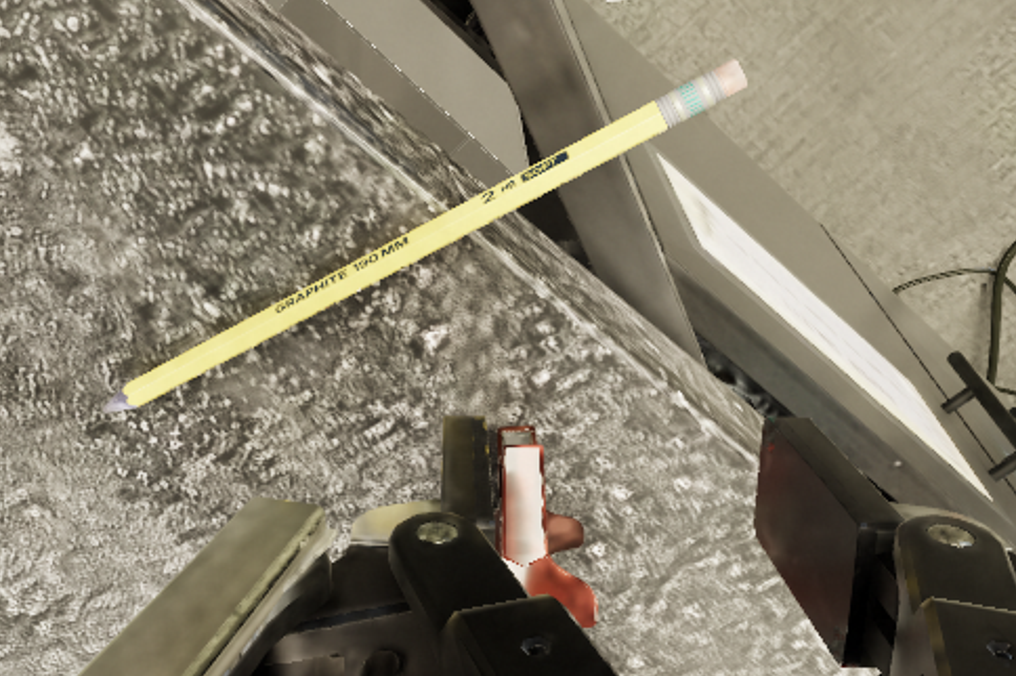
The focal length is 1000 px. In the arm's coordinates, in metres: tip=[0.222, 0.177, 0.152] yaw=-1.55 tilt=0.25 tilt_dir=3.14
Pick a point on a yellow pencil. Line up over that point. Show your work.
Yellow pencil: pixel (548, 177)
Going straight down, the gripper lands at: (550, 165)
Offset right in the image ≈ -0.006 m
Offset up in the image ≈ 0.016 m
Image right, in the arm's axes = (cos(yaw), sin(yaw)) = (cos(-1.55), sin(-1.55)) = (0.021, -1.000)
Image up, in the arm's axes = (-sin(yaw), cos(yaw)) = (1.000, 0.021)
Move = offset right * image right + offset up * image up = -0.006 * (0.021, -1.000) + 0.016 * (1.000, 0.021) = (0.016, 0.006) m
Target = tip + move = (0.222, 0.177) + (0.016, 0.006) = (0.238, 0.183) m
Distance to move = sqrt(0.016^2 + 0.006^2) = 0.017 m
Lined up before moving (within 0.02 m)? 0.017 < 0.02, so yes
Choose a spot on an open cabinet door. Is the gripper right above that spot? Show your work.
Open cabinet door: pixel (542, 91)
Going straight down, the gripper lands at: (550, 165)
Offset right in the image ≈ -0.004 m
Offset up in the image ≈ 0.021 m
Image right, in the arm's axes = (cos(yaw), sin(yaw)) = (cos(-1.55), sin(-1.55)) = (0.021, -1.000)
Image up, in the arm's axes = (-sin(yaw), cos(yaw)) = (1.000, 0.021)
Move = offset right * image right + offset up * image up = -0.004 * (0.021, -1.000) + 0.021 * (1.000, 0.021) = (0.021, 0.004) m
Target = tip + move = (0.222, 0.177) + (0.021, 0.004) = (0.243, 0.181) m
Distance to move = sqrt(0.021^2 + 0.004^2) = 0.021 m
Lined up (within 0.02 m)? 0.021 >= 0.02, so no
